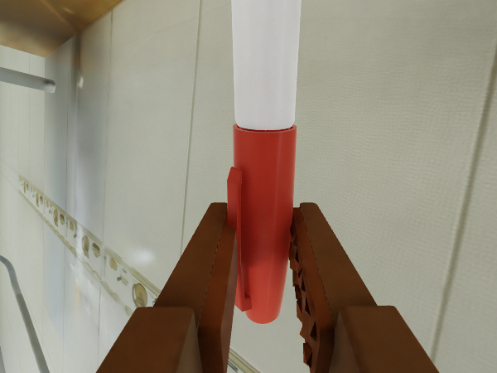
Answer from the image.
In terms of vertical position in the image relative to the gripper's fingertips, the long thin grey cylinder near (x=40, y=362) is further down.
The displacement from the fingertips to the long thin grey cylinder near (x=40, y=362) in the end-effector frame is 266 mm left, 278 mm down and 144 mm forward.
